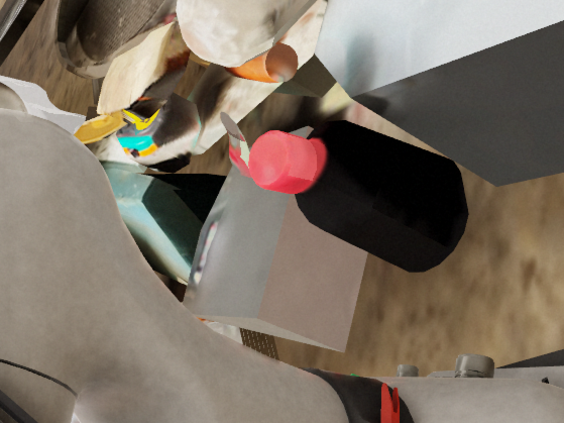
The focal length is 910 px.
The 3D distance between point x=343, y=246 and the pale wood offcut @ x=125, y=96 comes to 0.223 m.
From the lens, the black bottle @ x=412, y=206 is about 0.642 m away.
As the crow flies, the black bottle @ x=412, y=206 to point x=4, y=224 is 0.337 m.
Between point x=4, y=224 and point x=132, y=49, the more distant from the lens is point x=132, y=49.
